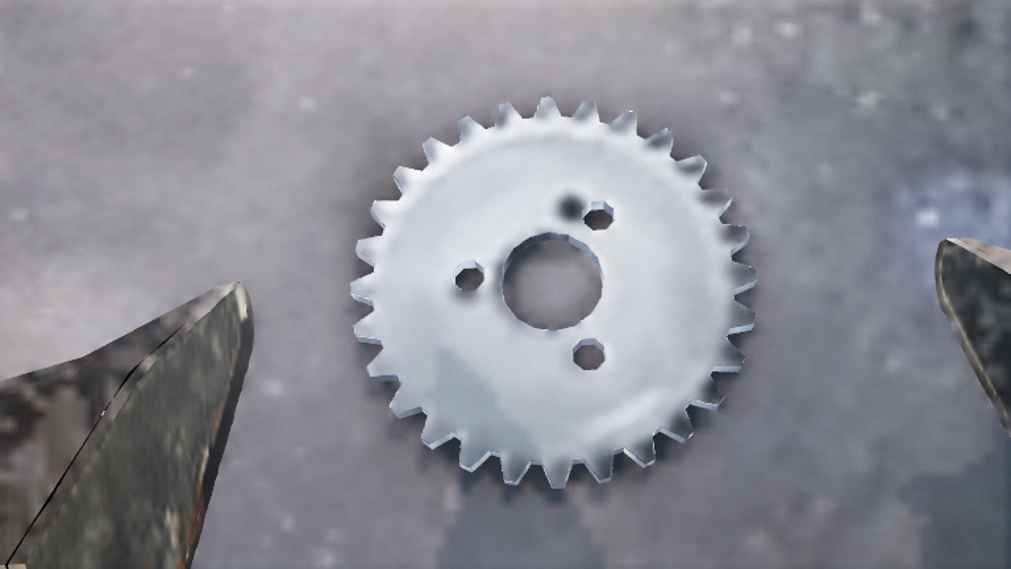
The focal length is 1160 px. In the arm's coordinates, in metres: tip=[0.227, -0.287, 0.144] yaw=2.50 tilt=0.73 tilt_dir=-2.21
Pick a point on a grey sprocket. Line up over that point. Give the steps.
Grey sprocket: at (656, 295)
Going straight down, the gripper lands at: (584, 362)
Offset right in the picture ≈ 0.011 m
Offset up in the picture ≈ 0.008 m
Picture right, in the arm's axes = (cos(yaw), sin(yaw)) = (cos(2.50), sin(2.50)) = (-0.801, 0.598)
Picture up, in the arm's axes = (-sin(yaw), cos(yaw)) = (-0.598, -0.801)
Move = offset right × picture right + offset up × picture up = 0.011 × (-0.801, 0.598) + 0.008 × (-0.598, -0.801) = (-0.014, 0.000) m
Target = tip + move = (0.227, -0.287) + (-0.014, 0.000) = (0.213, -0.287) m
Distance to move = √((-0.014)² + 0.000²) = 0.014 m
Lined up before the move (within 0.02 m)? 0.014 < 0.02, so yes
